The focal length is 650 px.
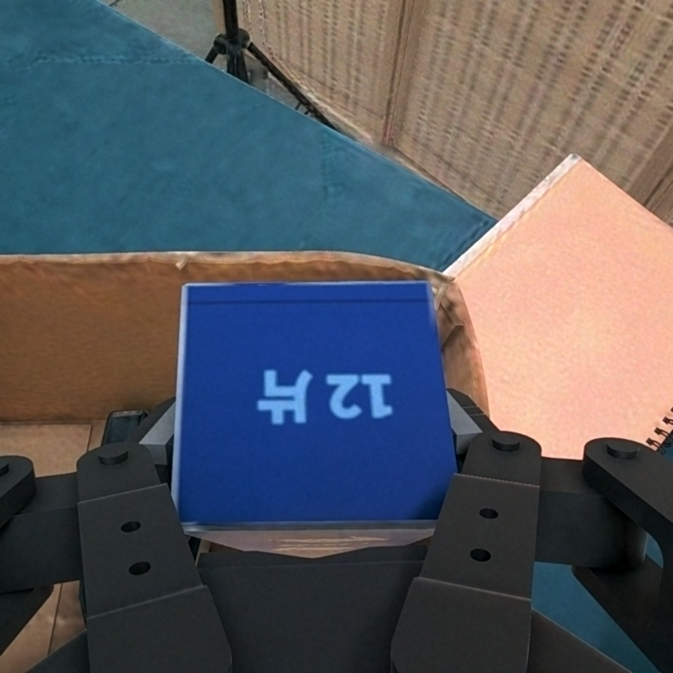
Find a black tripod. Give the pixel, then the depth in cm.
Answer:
(223,42), 108.9 cm

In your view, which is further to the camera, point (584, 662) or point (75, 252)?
point (75, 252)

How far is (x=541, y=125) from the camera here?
104.7 cm

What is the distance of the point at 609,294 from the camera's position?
37.9cm

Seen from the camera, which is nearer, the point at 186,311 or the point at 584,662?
the point at 584,662

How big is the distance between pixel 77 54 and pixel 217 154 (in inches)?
5.41

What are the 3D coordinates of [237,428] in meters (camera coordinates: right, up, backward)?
(-0.016, -0.015, -0.104)

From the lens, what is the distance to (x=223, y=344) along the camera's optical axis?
0.112m

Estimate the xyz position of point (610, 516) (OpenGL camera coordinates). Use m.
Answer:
(0.045, -0.030, -0.107)

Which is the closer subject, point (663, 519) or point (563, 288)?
point (663, 519)

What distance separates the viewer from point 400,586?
80 mm

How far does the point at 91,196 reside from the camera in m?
0.404

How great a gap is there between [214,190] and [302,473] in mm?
337

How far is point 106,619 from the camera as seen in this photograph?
0.063 metres

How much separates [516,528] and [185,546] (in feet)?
0.134

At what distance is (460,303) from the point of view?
208 millimetres

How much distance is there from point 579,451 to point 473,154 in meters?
0.967

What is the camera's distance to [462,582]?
71 millimetres
